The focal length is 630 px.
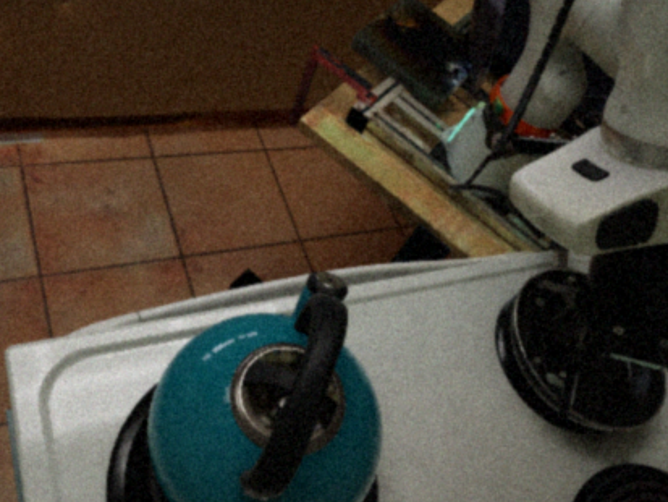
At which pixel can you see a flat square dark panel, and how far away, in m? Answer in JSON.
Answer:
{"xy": [401, 39], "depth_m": 1.187}

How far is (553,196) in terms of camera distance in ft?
1.037

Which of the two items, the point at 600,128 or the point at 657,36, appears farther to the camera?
the point at 600,128

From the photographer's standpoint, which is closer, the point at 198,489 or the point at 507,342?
the point at 198,489

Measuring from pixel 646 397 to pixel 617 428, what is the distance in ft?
0.307

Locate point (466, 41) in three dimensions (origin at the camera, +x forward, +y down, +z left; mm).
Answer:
(1250, -413, -261)

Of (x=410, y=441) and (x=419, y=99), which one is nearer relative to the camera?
(x=410, y=441)

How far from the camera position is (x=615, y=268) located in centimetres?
35.2

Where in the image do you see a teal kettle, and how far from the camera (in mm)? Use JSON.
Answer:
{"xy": [322, 484], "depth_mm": 477}

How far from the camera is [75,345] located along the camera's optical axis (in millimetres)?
581

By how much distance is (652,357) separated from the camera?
15.31 inches

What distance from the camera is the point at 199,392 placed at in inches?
19.11

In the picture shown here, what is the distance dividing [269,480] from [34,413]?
0.245 meters

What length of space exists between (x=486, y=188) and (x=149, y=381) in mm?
360

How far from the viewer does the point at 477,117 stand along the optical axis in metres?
1.041

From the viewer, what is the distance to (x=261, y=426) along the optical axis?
0.474 m

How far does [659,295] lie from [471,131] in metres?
0.743

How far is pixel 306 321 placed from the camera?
532 mm

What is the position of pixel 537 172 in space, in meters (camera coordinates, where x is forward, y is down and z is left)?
(0.337, -0.042, -0.109)
